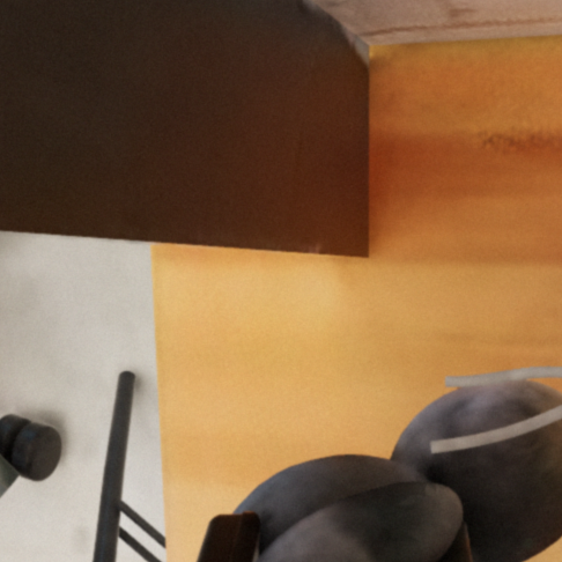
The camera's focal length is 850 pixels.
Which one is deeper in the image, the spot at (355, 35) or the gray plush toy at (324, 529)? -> the spot at (355, 35)
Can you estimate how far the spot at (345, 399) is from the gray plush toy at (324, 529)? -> 12.2 centimeters
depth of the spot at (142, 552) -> 73.6 centimeters
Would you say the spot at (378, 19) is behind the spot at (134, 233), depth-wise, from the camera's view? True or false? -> true
